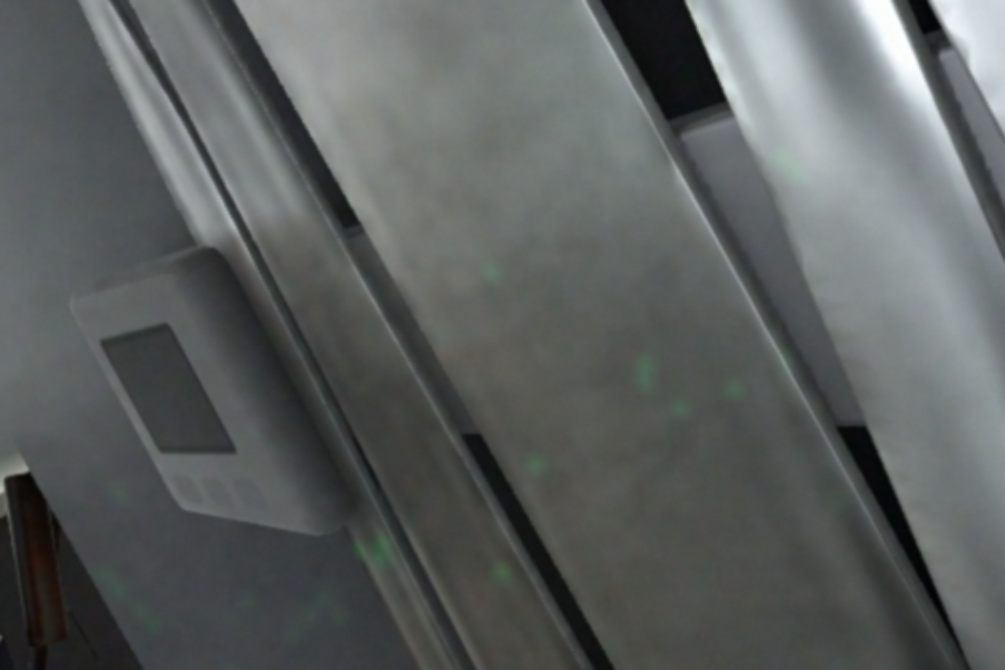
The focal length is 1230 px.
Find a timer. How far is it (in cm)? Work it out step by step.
Position in the image: (174, 385)
Endpoints: (138, 264), (278, 528)
Span in pixels = √((278 − 138)² + (528 − 264)²) = 299 px
True span ≈ 6.5 cm
Distance from the camera = focal length × true span ÷ span in pixels = 1230 × 6.5 ÷ 299 = 26.7 cm
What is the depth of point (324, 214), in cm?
21.0
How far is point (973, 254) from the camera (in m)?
0.118
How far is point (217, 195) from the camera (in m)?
0.238
